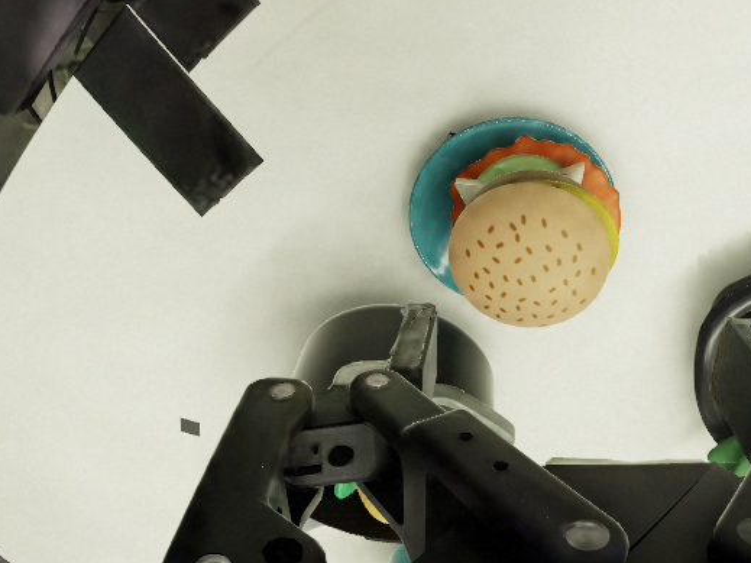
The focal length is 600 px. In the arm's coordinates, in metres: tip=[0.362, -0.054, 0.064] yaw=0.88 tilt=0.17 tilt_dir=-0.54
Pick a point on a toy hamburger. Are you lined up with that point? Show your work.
Toy hamburger: at (544, 245)
Where the gripper would land: (555, 237)
Gap right in the picture ≈ -0.004 m
Gap up in the picture ≈ -0.003 m
Picture right, in the arm's axes = (cos(yaw), sin(yaw)) = (cos(0.88), sin(0.88)) = (0.637, 0.771)
Picture up, in the arm's axes = (-sin(yaw), cos(yaw)) = (-0.771, 0.637)
Move = gap right × picture right + gap up × picture up = -0.004 × (0.637, 0.771) + (-0.003) × (-0.771, 0.637) = (0.000, -0.005) m
New position = tip + move = (0.362, -0.054) + (0.000, -0.005) = (0.362, -0.059) m
Length of the move = √(0.000² + (-0.005)²) = 0.005 m
Lined up (within 0.02 m)? 0.005 < 0.02, so yes
